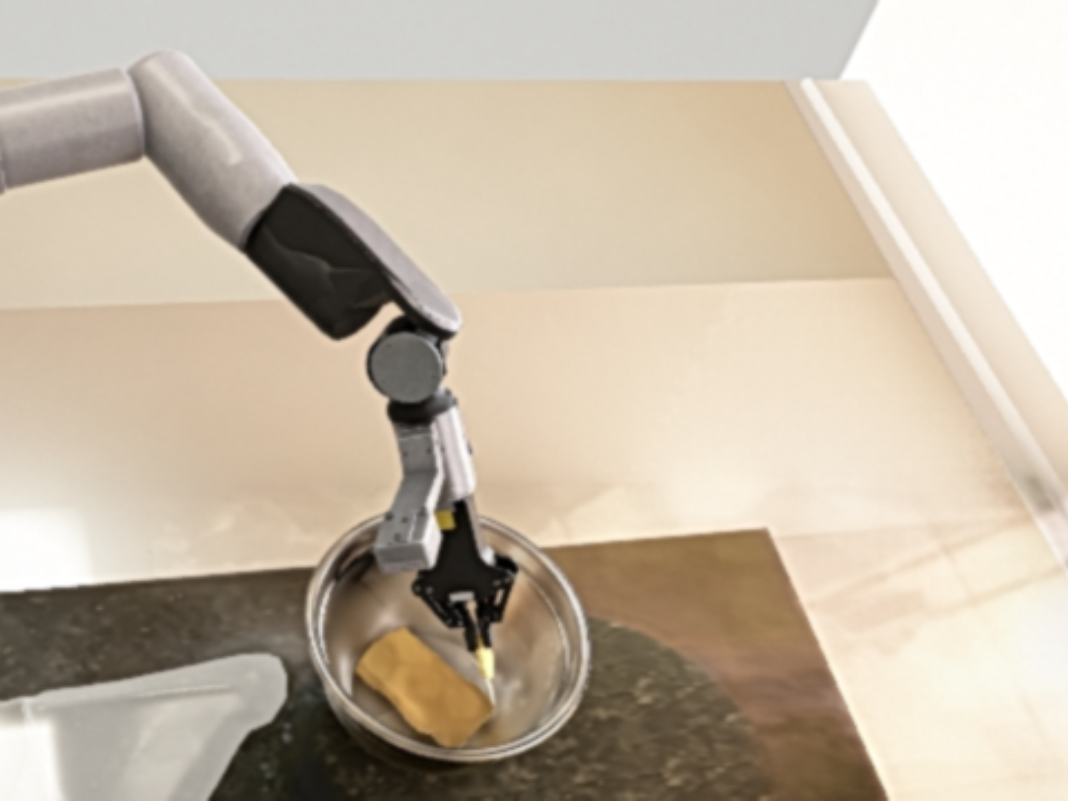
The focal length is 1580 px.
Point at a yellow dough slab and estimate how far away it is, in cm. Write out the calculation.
Location: (388, 666)
Edge pixels: (376, 642), (473, 731)
Span in the image = sqrt((473 - 376)^2 + (731 - 642)^2) = 132 px
True span ≈ 12.4 cm
Distance = focal length * true span / span in the image = 1580 * 12.4 / 132 = 148.4 cm
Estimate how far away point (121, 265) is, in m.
2.980
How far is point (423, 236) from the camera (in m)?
3.181
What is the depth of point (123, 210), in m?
3.077
